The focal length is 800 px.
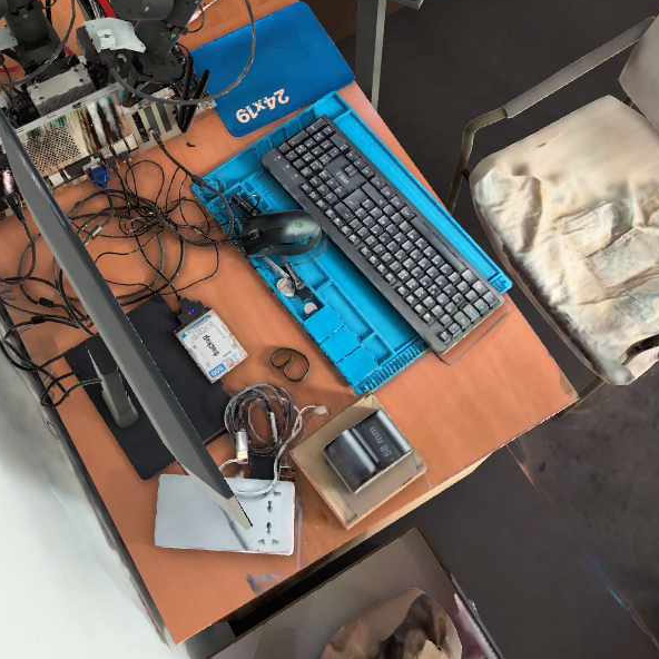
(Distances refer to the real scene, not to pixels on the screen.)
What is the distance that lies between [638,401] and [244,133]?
119.4cm

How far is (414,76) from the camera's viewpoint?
2.258 metres

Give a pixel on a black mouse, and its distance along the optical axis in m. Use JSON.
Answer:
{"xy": [272, 226], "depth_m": 1.235}

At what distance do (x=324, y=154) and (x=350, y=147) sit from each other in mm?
44

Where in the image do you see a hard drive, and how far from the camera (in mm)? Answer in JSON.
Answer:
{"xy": [202, 340], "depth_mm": 1216}

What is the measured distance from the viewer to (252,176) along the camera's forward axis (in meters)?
1.314

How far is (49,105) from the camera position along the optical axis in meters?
1.221

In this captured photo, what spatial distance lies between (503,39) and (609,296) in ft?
3.462

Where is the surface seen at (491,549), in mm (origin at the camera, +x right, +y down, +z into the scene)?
(371, 504, 1848)

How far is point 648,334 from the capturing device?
1512mm

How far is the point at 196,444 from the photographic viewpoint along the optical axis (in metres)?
0.790

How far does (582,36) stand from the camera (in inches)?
90.40

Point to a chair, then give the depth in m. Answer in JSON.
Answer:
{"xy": [620, 233], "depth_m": 1.628}

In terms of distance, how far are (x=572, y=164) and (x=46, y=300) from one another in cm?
107.4

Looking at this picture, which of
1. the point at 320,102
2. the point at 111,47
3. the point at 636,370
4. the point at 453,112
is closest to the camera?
the point at 111,47

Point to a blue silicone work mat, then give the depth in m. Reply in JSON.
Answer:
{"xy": [384, 340], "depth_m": 1.222}

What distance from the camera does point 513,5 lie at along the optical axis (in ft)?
7.654

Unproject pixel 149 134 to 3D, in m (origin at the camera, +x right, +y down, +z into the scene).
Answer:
(-0.293, -0.318, 1.305)

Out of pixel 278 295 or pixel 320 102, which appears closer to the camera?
pixel 278 295

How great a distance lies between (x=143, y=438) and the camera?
46.38 inches

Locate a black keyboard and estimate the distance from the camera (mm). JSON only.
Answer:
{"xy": [432, 272], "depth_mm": 1236}

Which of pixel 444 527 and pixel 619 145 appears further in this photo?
pixel 444 527
